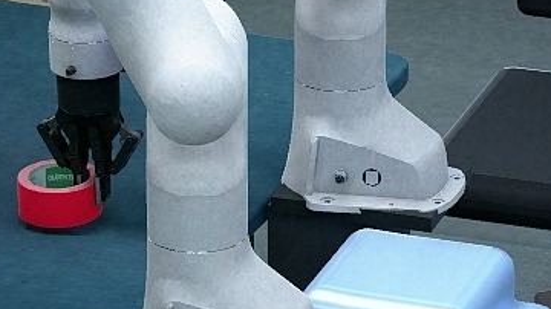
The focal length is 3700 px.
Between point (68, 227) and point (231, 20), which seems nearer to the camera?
point (231, 20)

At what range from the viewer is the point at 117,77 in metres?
4.36

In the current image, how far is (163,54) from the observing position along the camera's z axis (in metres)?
3.86

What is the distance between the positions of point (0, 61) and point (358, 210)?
2.330ft

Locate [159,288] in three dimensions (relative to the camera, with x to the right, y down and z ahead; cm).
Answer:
(-12.6, 14.5, 402.0)

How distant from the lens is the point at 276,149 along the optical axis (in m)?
4.66

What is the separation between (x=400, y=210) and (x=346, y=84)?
0.538 feet

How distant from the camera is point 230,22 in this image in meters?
3.98

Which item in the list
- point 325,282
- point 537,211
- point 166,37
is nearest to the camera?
point 166,37

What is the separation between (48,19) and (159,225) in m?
1.14

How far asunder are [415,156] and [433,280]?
0.26m

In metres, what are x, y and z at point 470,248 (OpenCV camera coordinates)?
(0.227, 0.109, 4.297)

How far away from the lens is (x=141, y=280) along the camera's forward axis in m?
4.29

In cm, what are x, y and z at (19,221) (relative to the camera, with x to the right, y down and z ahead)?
(-30.8, 8.0, 444.9)

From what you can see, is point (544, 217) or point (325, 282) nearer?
point (325, 282)

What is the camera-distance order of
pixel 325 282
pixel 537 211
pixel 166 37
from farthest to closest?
pixel 537 211 → pixel 325 282 → pixel 166 37

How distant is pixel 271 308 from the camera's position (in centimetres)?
400.7

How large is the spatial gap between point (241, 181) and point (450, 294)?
32.9cm

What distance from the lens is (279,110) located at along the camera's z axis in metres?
4.78

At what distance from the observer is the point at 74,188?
4397mm

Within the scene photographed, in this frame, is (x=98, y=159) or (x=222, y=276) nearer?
(x=222, y=276)

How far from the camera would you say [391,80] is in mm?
4876

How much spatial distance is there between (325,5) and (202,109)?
60.2cm
